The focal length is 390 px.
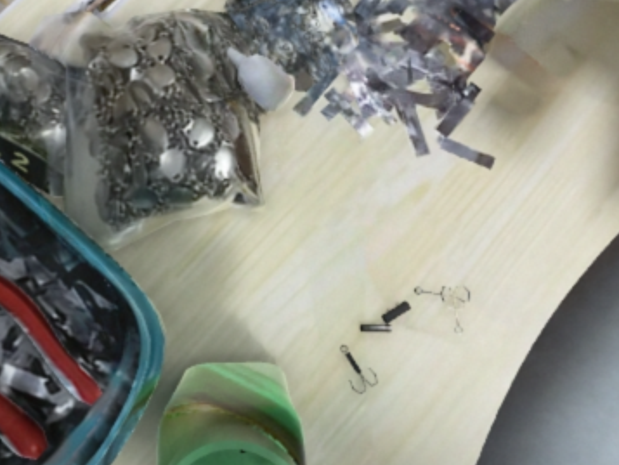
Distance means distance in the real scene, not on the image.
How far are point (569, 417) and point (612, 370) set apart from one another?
1.58 inches

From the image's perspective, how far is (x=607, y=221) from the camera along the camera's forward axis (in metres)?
0.286

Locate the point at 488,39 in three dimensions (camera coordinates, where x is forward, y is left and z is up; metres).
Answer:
(0.279, -0.103, 0.122)

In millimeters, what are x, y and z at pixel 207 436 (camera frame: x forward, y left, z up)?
(117, 34, -64)

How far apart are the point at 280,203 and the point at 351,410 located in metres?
0.124

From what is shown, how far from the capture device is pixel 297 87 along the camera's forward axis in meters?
0.248

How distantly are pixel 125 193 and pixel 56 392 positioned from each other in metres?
0.103

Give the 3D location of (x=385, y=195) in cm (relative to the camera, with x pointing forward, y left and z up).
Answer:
(25.4, -3.9, 2.3)

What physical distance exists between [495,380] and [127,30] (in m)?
0.299

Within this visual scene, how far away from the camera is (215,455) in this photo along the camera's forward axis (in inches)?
7.93

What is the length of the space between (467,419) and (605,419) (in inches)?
3.72

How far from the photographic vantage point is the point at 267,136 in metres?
0.241

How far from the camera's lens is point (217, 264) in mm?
222

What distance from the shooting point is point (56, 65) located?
201 millimetres

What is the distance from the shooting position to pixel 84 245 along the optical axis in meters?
0.154

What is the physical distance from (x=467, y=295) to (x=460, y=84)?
13.1 cm

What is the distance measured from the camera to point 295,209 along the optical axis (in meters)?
0.239

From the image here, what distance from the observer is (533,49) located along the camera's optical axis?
0.961ft
